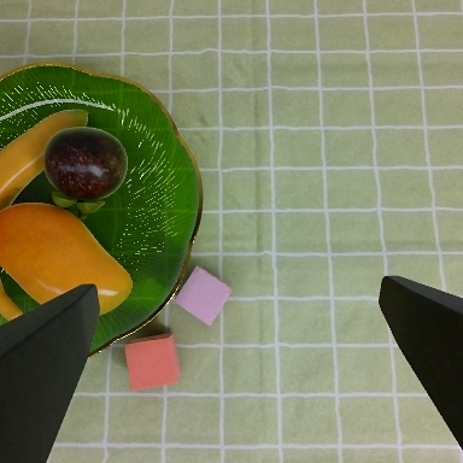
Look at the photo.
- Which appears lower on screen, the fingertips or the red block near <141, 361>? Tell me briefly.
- The red block near <141, 361> is lower in the 2D image.
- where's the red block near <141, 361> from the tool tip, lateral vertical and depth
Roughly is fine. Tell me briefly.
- That's 0.06 m to the left, 0.13 m down and 0.12 m forward.
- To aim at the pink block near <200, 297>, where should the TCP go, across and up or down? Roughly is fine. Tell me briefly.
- 0.01 m to the left and 0.09 m down, then it's aligned.
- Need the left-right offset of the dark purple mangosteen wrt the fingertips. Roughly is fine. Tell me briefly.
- 0.11 m to the left, approximately.
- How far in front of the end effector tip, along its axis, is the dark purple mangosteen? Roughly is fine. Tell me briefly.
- 0.16 m along the approach axis.
